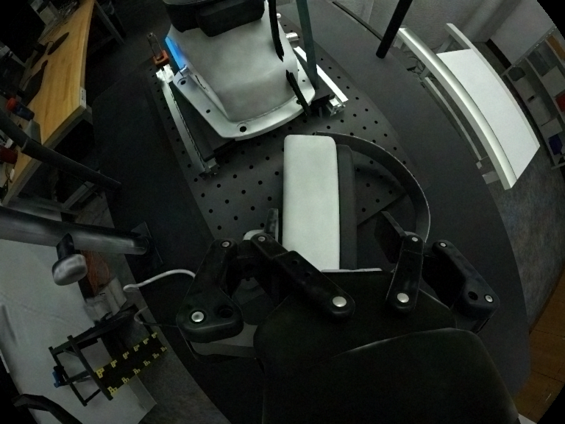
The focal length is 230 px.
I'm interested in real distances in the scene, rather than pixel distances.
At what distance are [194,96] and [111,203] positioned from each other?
224mm

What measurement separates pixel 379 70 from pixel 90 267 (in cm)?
202.8

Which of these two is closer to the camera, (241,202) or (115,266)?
(241,202)

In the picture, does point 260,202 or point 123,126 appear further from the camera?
point 123,126

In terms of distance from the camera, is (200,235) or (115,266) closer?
(200,235)

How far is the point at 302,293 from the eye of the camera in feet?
0.267

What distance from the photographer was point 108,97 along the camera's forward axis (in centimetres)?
34.5

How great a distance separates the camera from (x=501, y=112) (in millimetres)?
735

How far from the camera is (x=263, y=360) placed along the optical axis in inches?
2.50

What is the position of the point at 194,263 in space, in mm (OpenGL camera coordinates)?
(-122, -71, -295)

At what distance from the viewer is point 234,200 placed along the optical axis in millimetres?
296

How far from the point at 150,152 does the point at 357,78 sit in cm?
38.0

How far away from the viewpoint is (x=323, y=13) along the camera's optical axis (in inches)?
14.99

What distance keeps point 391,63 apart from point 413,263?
0.446 metres

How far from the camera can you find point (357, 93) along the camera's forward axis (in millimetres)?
325

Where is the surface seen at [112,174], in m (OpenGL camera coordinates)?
(-0.296, 0.066, -0.316)

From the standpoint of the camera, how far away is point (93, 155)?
1054 millimetres
